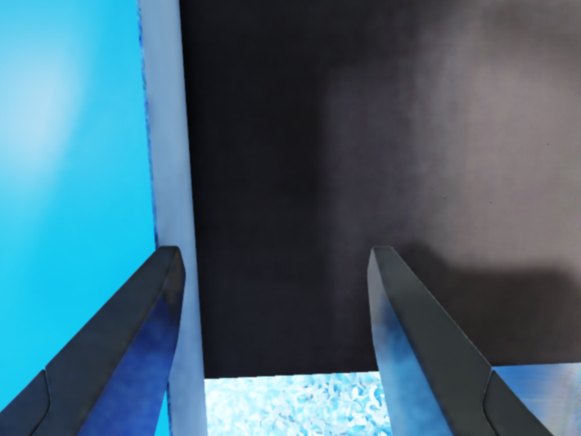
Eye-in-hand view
pixel (x=190, y=347) or pixel (x=135, y=186) farther away ... pixel (x=190, y=347)
3D dist pixel (x=71, y=137) to pixel (x=500, y=395) (m) ... 0.09
distance between pixel (x=111, y=76) and pixel (x=190, y=347) (m) ... 0.07
sensor-to-pixel (x=500, y=395) distance (m) ... 0.06
pixel (x=176, y=174) camera distance (m) ... 0.11
d(pixel (x=135, y=186), pixel (x=176, y=174)) (m) ... 0.02
